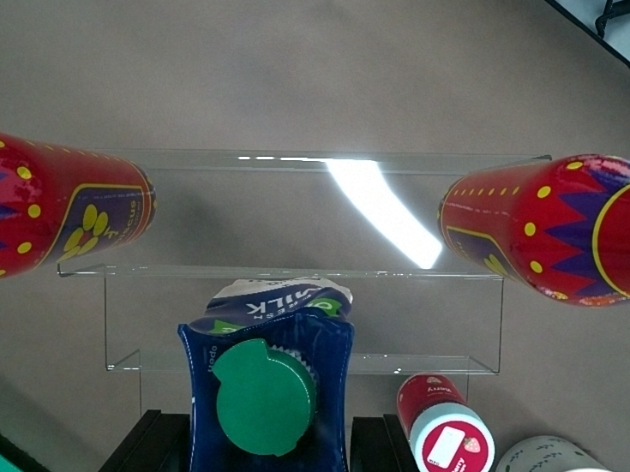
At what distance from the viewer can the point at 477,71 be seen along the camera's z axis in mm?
407

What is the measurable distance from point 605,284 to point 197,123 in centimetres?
35.5

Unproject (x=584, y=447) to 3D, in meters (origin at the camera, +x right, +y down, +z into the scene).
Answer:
(0.251, 0.198, 0.437)

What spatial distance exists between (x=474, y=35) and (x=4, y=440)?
56.5 centimetres

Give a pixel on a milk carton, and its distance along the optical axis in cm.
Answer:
(239,381), 14.6 cm

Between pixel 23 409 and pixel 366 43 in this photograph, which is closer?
pixel 366 43

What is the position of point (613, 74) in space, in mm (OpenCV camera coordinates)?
(251, -136, 396)

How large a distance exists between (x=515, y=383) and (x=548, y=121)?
23.8 centimetres

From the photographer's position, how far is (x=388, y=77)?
0.408 m

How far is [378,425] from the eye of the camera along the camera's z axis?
152 millimetres

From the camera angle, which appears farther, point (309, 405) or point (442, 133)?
point (442, 133)

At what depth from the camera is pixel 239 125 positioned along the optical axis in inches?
16.23

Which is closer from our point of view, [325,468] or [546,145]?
[325,468]

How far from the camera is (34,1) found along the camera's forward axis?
404 mm

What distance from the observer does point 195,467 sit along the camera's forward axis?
14.0cm

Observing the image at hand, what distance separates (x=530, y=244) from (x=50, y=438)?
469 millimetres

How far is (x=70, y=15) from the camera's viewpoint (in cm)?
40.5

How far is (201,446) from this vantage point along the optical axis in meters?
0.143
